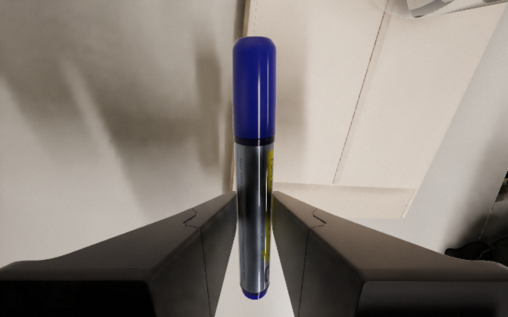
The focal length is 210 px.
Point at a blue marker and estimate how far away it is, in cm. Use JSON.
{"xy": [256, 201], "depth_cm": 9.1}
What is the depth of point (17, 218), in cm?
18.6
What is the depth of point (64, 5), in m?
0.13
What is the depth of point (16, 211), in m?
0.18
